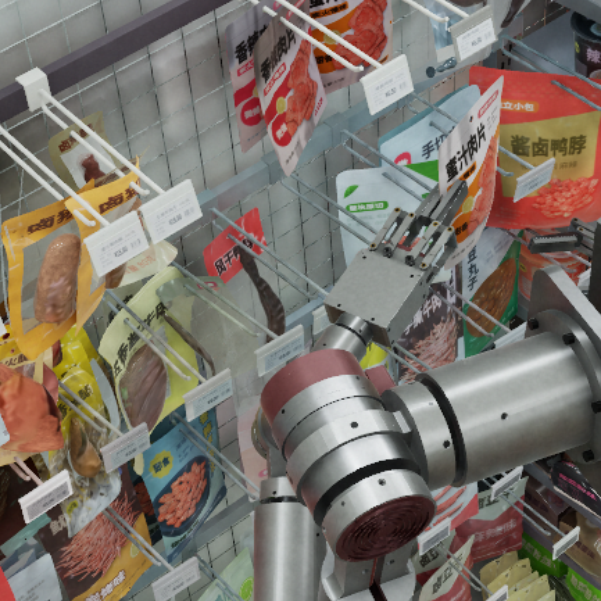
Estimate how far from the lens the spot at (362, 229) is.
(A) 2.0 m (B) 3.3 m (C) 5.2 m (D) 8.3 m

(A)

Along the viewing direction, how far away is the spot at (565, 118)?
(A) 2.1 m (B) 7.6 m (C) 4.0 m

(A)

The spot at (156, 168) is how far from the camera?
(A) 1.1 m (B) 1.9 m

(B)

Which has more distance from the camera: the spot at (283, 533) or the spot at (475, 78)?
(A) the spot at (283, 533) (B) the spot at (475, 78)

(B)

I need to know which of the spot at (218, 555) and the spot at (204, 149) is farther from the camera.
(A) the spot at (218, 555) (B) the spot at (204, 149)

(A)

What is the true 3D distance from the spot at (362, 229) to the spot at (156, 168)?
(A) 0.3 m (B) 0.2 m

(A)

